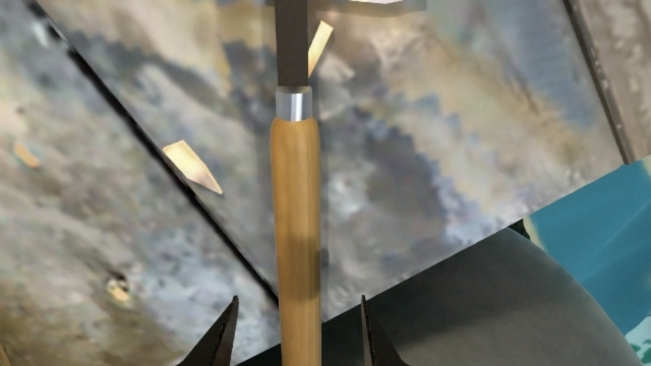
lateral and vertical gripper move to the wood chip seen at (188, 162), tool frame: left 29 mm; up 35 mm
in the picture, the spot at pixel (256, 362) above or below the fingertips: below
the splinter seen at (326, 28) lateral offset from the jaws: right 7 mm
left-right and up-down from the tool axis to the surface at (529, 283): right 130 mm; down 101 mm
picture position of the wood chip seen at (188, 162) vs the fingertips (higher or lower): higher
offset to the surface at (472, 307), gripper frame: right 85 mm; down 91 mm; forward 102 mm
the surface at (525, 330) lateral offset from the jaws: right 112 mm
